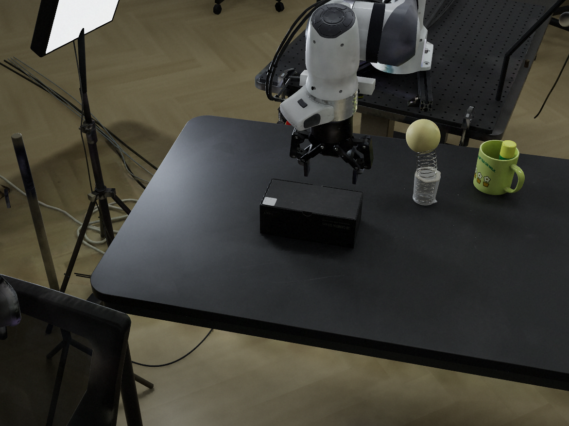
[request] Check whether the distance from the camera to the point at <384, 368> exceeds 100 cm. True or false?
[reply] true
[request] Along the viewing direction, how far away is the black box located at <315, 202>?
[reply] 151 cm
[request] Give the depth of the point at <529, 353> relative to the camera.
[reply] 129 cm
